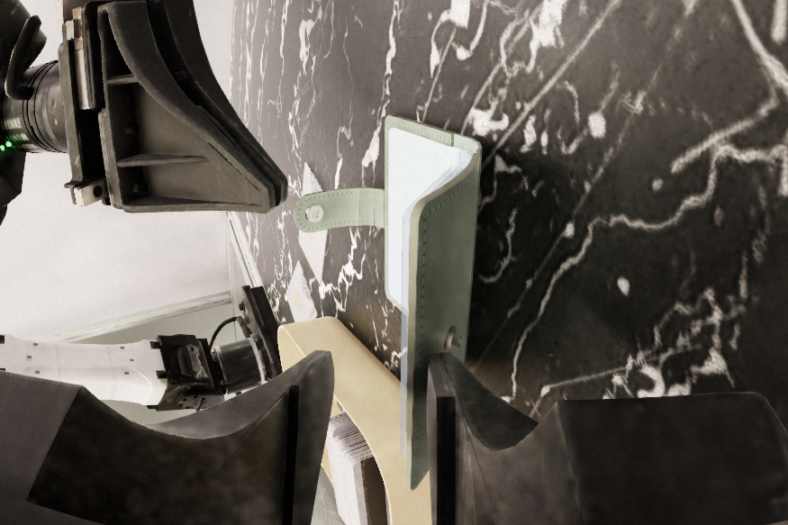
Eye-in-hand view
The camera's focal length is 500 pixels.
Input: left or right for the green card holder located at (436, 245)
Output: The green card holder? right.
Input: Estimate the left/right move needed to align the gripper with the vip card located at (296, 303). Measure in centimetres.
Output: My estimate is 11.1 cm to the left.
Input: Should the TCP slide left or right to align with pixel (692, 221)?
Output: My answer: right.
